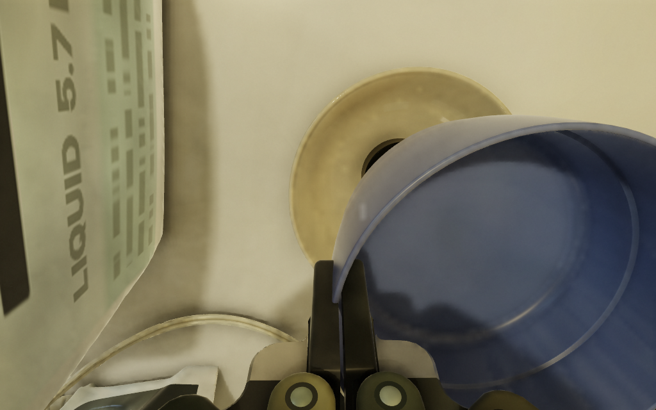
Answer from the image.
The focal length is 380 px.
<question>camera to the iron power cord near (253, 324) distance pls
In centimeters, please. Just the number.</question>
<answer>28.5</answer>
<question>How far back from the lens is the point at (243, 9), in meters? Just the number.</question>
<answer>0.227</answer>
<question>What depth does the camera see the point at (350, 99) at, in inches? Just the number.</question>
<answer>8.3</answer>
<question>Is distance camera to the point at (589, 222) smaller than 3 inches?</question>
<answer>Nope</answer>
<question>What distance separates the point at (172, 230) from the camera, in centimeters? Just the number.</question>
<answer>27.0</answer>
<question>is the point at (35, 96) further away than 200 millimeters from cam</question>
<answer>Nope</answer>
